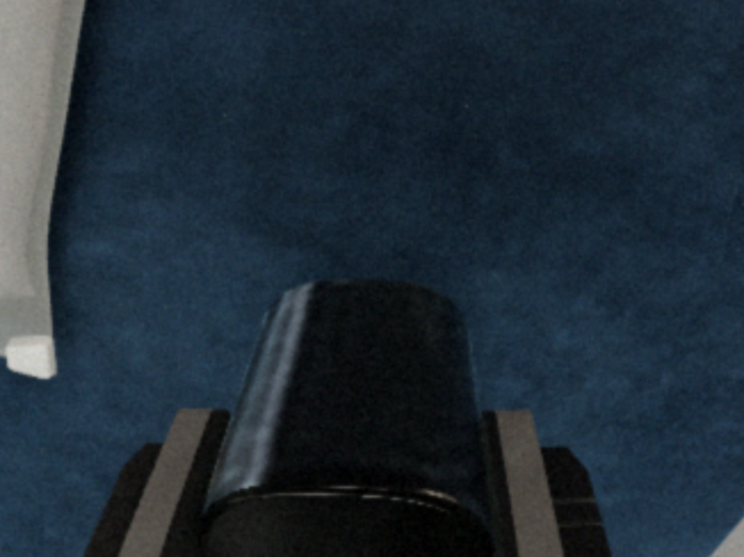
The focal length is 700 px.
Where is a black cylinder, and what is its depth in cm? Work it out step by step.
Location: (407, 526)
Opposite edges: (219, 458), (483, 458)
Size in pixels = 483 − 219 = 264 px
Actual size ≈ 3.3 cm
Distance from the camera = focal length × actual size / size in pixels = 700 × 3.3 / 264 = 8.8 cm
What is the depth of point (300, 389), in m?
0.092
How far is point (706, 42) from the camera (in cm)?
12.5
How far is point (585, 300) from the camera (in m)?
0.158
